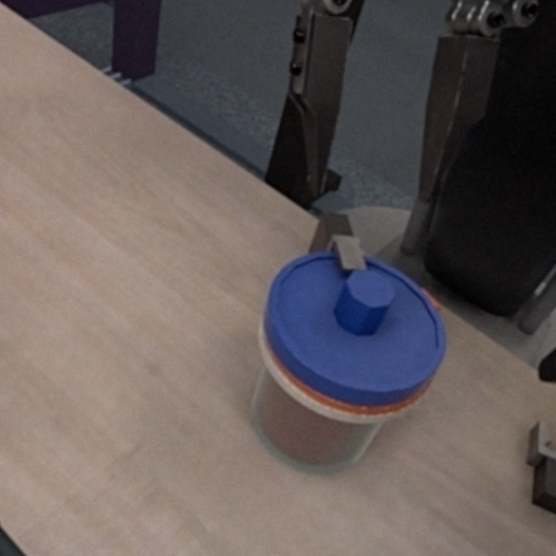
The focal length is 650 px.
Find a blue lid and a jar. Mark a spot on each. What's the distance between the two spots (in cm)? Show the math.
Blue lid: at (379, 307), depth ~ 23.1 cm
Jar: at (286, 435), depth ~ 26.5 cm
Offset across the image ~ 6.2 cm
Depth offset = 26.5 - 23.1 = 3.4 cm
Total distance = sqrt(offset across the image**2 + depth offset**2) = sqrt(6.2**2 + 3.4**2) = 7.1 cm
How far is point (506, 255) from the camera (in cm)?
68.9
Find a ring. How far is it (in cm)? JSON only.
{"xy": [343, 407], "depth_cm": 23.0}
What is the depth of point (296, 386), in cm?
23.5
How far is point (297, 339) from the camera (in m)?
0.233
